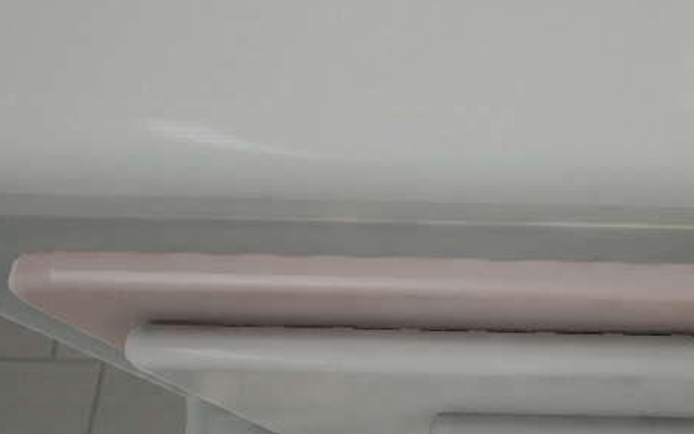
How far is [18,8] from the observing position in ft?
0.162

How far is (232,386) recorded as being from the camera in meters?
0.077

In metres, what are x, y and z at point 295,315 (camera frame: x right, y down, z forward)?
(-0.004, 0.009, 0.067)

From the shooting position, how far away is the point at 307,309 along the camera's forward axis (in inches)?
2.56

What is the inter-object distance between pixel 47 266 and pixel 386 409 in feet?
0.125

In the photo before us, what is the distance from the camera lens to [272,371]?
0.068m

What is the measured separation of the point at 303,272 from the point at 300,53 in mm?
21

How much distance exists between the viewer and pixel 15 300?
0.081m

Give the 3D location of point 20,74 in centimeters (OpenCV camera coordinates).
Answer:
(-1.8, -0.8, 4.7)

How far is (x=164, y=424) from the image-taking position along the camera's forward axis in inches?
56.83

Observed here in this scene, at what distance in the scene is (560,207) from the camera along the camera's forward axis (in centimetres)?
4.2

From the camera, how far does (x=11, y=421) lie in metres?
1.505

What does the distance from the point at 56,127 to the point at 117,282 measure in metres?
0.021

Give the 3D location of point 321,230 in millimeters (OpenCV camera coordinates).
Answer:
(-2, 1, 56)

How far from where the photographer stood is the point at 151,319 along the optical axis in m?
0.072
